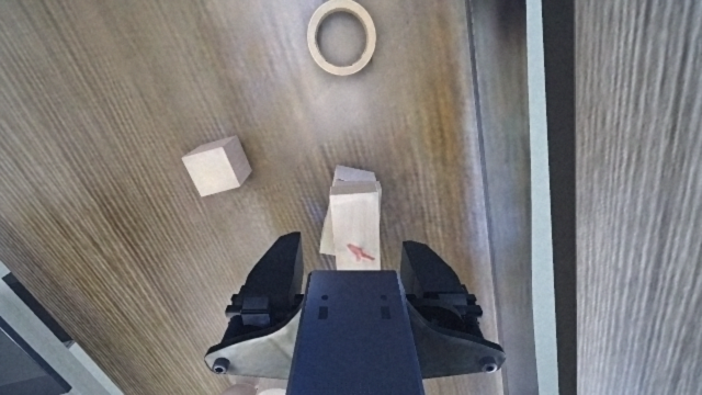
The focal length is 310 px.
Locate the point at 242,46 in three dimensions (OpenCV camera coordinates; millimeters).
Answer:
(-70, -97, 200)

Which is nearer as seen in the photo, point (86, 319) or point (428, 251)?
point (428, 251)

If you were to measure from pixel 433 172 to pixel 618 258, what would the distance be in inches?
5.45

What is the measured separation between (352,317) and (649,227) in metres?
0.108

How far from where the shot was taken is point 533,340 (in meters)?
0.307

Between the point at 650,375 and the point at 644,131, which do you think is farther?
the point at 650,375

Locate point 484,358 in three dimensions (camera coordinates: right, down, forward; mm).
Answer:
(45, 54, 105)

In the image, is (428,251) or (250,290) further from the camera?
(428,251)

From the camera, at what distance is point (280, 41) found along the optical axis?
0.200 m

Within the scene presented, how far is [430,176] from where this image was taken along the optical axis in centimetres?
24.1

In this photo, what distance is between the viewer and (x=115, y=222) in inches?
9.87

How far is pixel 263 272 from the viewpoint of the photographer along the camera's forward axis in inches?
4.99

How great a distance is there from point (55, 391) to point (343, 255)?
35.8cm

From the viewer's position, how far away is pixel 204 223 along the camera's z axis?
9.97 inches

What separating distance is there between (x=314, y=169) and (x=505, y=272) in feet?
0.618

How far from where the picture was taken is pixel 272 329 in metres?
0.102

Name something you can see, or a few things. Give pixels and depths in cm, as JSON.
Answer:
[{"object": "flat wooden block", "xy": [351, 201], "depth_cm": 18.3}, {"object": "wooden ring", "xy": [318, 12], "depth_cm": 18.0}]

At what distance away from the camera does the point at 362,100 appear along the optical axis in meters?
0.216
